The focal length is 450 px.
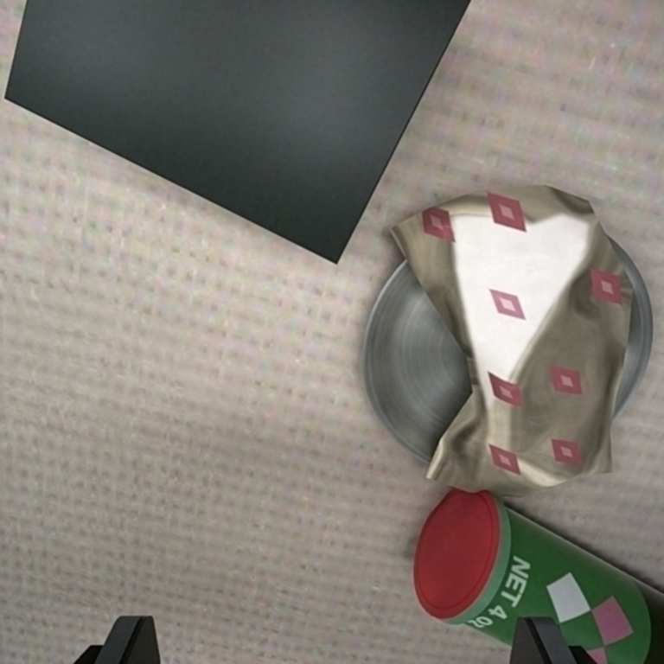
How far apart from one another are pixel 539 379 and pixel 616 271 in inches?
2.25

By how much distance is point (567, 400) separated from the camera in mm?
208

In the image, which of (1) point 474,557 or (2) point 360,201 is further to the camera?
(1) point 474,557

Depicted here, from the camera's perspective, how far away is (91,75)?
5.01 inches

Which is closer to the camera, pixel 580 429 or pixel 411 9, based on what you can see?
pixel 411 9

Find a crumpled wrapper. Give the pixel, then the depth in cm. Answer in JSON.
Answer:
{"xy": [486, 261], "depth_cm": 18.9}

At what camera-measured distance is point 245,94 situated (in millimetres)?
129

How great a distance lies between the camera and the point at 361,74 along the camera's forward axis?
12.7 centimetres

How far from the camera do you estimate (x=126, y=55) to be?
0.412 ft

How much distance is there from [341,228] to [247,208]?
29 mm

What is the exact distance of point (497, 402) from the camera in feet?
0.69

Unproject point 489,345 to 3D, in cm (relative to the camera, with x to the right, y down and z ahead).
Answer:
(6.9, 0.6, 19.9)

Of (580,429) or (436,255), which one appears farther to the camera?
(580,429)

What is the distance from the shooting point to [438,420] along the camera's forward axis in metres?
0.25

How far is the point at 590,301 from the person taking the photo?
19.3 centimetres

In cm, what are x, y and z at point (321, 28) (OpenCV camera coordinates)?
(-0.3, -8.3, 12.4)

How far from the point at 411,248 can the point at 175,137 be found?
107mm

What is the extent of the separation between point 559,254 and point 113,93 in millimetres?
168
